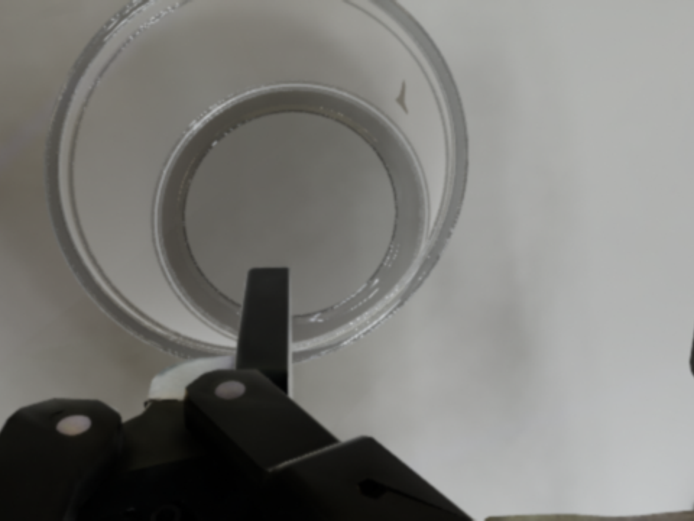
For this photo, is pixel (531, 491) or pixel (271, 463) closer to the camera?
pixel (271, 463)

Estimate the camera's range to pixel (5, 274).
339 millimeters

Camera distance of pixel (58, 384)?
330 millimeters

How far into the scene is pixel (352, 392), counting from the camera?
321 millimeters

Let me check the distance from pixel (505, 60) to pixel (58, 384).
195 millimeters

